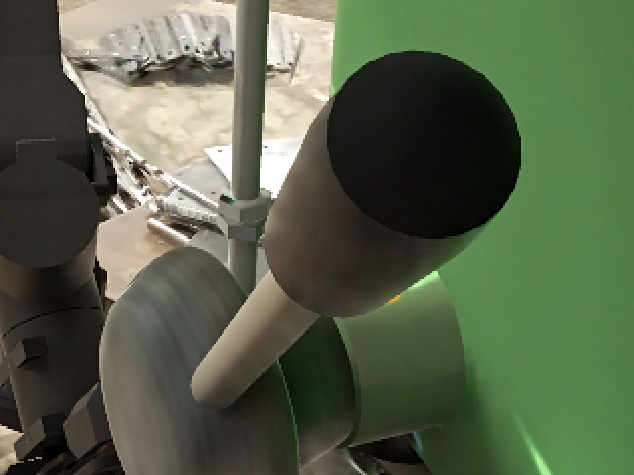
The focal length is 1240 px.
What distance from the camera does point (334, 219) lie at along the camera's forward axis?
0.131m

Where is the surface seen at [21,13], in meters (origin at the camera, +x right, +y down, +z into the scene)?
(-0.176, -0.133, 0.719)

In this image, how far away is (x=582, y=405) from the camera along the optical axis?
0.971ft

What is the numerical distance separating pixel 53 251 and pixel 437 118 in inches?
18.58

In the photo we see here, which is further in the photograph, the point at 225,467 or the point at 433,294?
the point at 433,294

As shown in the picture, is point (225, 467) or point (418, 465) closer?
point (225, 467)

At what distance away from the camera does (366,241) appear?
13.0 cm

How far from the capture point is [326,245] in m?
0.138

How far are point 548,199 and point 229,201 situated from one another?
11.3 cm

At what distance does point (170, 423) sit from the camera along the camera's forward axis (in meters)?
0.307

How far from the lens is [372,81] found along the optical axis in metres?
0.126

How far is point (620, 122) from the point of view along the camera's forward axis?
0.864 feet

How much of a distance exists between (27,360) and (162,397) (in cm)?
34.3

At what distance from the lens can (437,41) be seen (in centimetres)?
32.8

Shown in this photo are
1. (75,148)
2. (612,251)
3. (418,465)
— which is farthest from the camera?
(75,148)

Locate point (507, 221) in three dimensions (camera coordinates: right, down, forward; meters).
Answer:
(0.047, -0.004, 0.312)
